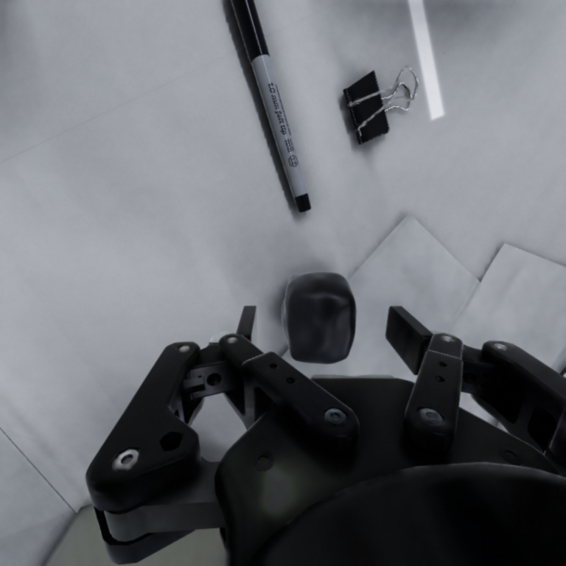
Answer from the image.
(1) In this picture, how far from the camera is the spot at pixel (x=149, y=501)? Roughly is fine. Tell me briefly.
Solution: Somewhere near 6 centimetres.
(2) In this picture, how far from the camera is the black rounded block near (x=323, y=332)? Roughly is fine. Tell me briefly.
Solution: Somewhere near 16 centimetres.
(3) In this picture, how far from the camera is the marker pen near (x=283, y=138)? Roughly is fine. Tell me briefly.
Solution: Somewhere near 16 centimetres.
